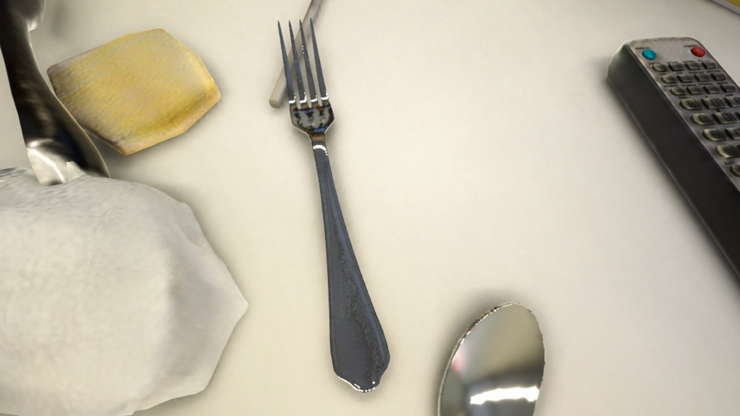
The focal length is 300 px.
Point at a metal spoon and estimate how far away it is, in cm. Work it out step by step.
Location: (508, 383)
Edge pixels: (443, 376), (537, 400)
Size in the image = sqrt((537 - 443)**2 + (400 - 376)**2) = 97 px
Real size ~ 3.4 cm
Distance = focal length * real size / size in the image = 300 * 3.4 / 97 = 10.5 cm
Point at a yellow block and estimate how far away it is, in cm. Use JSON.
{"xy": [122, 101], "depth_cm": 15.1}
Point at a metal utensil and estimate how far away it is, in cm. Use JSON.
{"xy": [367, 356], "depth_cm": 11.5}
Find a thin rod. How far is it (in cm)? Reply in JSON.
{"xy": [309, 13], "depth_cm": 19.2}
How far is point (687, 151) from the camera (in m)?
0.146
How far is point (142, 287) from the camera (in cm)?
9.5
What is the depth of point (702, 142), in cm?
14.2
